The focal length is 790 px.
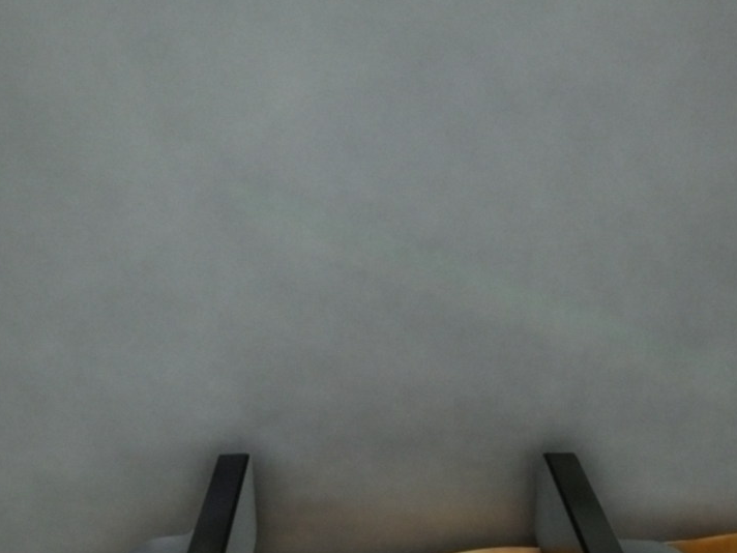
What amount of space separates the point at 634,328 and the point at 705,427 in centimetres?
2.8

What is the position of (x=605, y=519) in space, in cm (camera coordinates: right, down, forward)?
(4.3, 4.4, 14.4)

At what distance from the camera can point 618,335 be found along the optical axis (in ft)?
0.542

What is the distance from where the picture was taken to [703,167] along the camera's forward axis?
0.156 m

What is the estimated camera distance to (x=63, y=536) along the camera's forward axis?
7.05 inches

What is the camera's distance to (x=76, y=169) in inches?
6.19

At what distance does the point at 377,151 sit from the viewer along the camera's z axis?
6.13 inches

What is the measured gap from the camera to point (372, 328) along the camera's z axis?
165 millimetres

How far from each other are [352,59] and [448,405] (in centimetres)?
7.4

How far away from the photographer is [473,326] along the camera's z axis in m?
0.165

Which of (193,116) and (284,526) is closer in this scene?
(193,116)

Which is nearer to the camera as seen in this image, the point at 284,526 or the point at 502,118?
the point at 502,118

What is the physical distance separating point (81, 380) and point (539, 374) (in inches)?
3.84

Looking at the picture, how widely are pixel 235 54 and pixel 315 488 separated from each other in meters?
0.093

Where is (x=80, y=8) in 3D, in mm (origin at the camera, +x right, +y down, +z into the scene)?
(-55, -51, 149)

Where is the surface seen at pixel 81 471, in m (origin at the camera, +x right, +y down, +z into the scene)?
(-0.063, 0.043, 0.175)

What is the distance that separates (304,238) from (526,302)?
4.7 cm

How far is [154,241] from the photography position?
16.1 cm

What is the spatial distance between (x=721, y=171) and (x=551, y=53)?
0.041m

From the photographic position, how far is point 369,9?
0.488 ft
